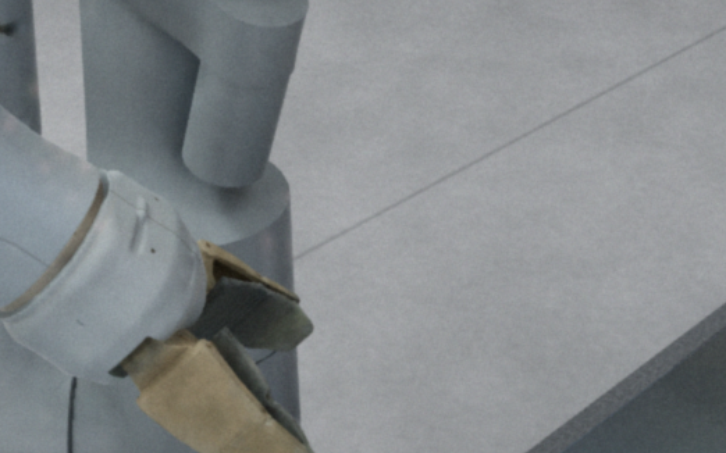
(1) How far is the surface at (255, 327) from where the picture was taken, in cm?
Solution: 81.7cm.
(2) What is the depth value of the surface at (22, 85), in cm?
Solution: 104.4cm.
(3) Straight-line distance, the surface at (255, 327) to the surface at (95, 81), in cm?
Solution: 24.7cm.
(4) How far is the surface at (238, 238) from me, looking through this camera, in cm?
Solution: 98.4cm.
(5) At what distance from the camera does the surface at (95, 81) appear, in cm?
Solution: 98.1cm.
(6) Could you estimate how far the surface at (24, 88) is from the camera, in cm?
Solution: 104.6cm.
